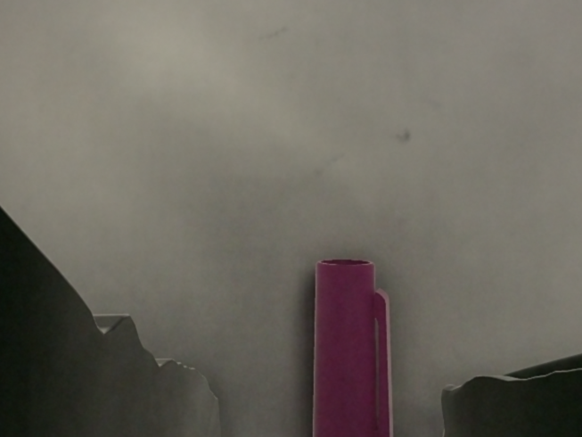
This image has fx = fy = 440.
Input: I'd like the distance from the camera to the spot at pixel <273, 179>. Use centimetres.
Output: approx. 8.8cm
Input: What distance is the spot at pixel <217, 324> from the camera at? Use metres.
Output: approx. 0.089m
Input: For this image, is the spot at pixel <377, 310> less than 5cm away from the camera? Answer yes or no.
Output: no
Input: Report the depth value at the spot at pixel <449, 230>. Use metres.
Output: approx. 0.088m
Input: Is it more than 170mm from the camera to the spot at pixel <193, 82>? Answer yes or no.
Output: no
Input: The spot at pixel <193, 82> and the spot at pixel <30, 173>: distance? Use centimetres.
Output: approx. 3.8cm
